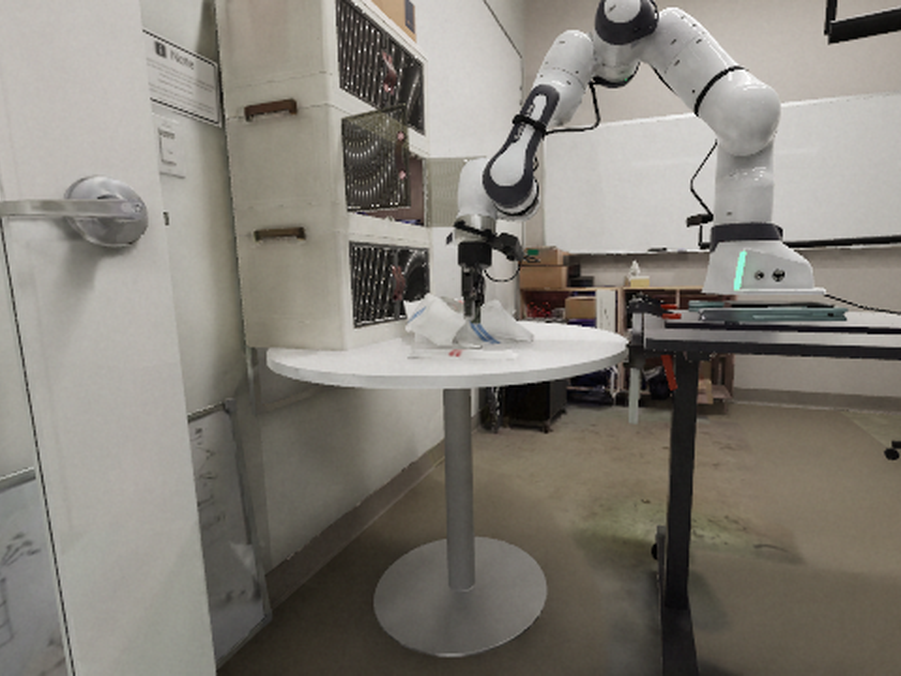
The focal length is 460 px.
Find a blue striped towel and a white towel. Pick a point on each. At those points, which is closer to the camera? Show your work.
Blue striped towel: at (500, 325), depth ≈ 111.9 cm
White towel: at (483, 355), depth ≈ 93.8 cm
Comparison: 93.8 < 111.9
Answer: white towel
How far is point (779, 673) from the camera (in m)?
1.053
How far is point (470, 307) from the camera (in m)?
0.946
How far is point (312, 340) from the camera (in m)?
1.071
